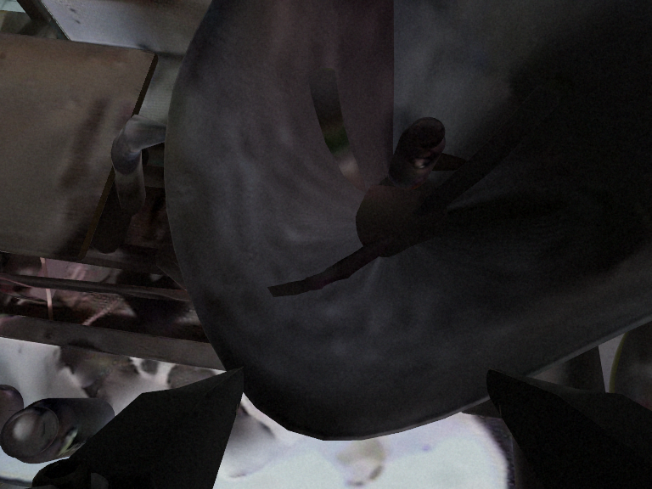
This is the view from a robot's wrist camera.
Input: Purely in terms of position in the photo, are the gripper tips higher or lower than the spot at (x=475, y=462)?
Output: higher
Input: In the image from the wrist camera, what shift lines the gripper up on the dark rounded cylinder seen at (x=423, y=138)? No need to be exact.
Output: right by 5 centimetres and up by 9 centimetres
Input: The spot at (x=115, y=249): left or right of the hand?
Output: left
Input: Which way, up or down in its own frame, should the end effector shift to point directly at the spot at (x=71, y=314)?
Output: down
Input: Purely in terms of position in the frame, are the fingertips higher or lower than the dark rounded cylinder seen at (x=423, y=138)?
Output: lower
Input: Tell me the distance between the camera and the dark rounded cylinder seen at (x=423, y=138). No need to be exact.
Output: 25 centimetres
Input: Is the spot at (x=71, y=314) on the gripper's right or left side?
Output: left
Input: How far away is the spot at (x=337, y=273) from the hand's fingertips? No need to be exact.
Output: 16 centimetres
